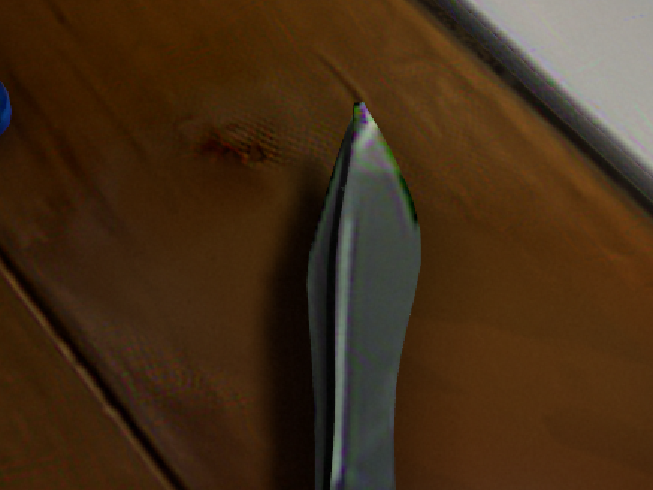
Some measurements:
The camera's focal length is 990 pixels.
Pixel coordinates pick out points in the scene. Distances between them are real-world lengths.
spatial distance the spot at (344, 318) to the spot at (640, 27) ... 93 mm
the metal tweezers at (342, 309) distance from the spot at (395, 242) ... 13 mm
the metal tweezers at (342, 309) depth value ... 132 mm
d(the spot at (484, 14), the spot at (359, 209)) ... 64 mm
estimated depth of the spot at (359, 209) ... 139 mm
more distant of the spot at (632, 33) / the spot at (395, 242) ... the spot at (632, 33)
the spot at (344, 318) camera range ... 131 mm
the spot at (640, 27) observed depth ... 185 mm
